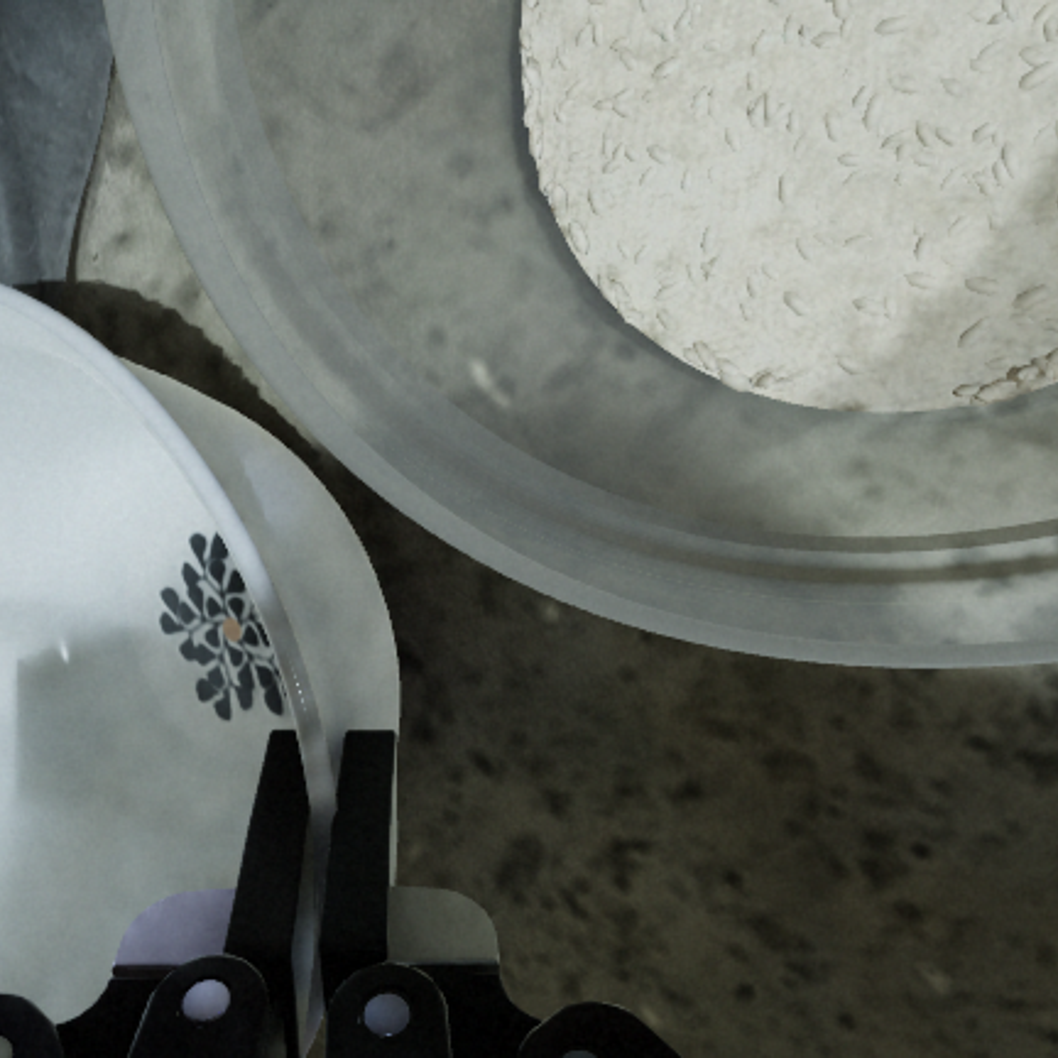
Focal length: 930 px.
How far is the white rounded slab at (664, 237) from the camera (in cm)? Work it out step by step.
Real span ~ 2.0 cm
Endpoints: (595, 281), (719, 203)
Span in the image = sqrt((719 - 595)**2 + (281 - 203)**2) = 146 px
Depth = focal length * real span / span in the image = 930 * 2.0 / 146 = 12.7 cm
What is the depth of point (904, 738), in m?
0.144
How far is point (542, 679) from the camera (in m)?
0.175
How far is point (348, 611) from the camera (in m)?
0.143
